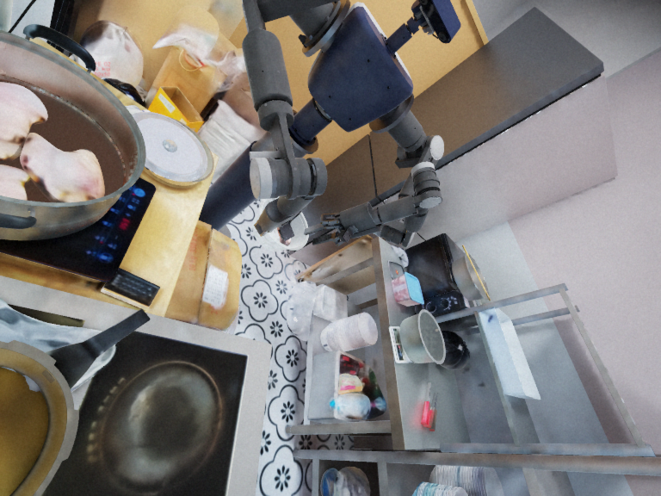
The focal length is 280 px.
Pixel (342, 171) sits 2.03 m from the camera.
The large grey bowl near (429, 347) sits 1.37 m from the camera.
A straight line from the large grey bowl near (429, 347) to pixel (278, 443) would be 0.97 m long.
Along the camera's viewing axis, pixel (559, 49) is 1.22 m out.
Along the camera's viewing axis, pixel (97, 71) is 1.50 m out.
